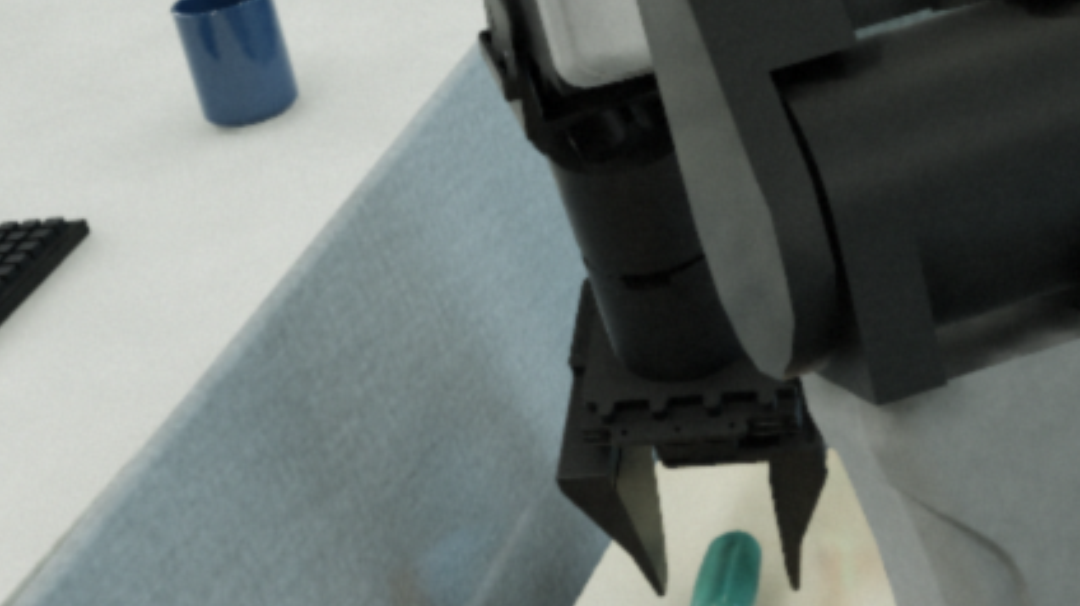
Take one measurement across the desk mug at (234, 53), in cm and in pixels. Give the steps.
True size ~ 7.7 cm
Opposite edges: (188, 67), (284, 39)
Size in the image = sqrt((284 - 188)**2 + (67 - 39)**2) = 100 px
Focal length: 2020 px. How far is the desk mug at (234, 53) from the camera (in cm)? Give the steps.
Distance = focal length * true size / size in the image = 2020 * 7.7 / 100 = 155.5 cm
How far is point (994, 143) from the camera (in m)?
0.390
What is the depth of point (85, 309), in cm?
134.0
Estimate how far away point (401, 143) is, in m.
1.015
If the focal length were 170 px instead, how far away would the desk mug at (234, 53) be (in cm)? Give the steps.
Distance = focal length * true size / size in the image = 170 * 7.7 / 100 = 13.1 cm
